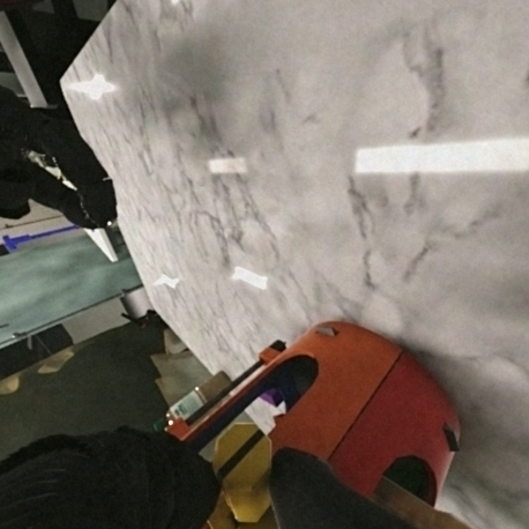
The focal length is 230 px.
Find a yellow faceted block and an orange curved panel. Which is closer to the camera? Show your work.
Yellow faceted block: pixel (244, 477), depth ≈ 6.1 cm
Orange curved panel: pixel (348, 356), depth ≈ 16.4 cm
Comparison: 6.1 < 16.4
Closer: yellow faceted block
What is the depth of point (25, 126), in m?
0.14
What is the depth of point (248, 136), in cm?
19.4
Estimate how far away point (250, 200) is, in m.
0.23
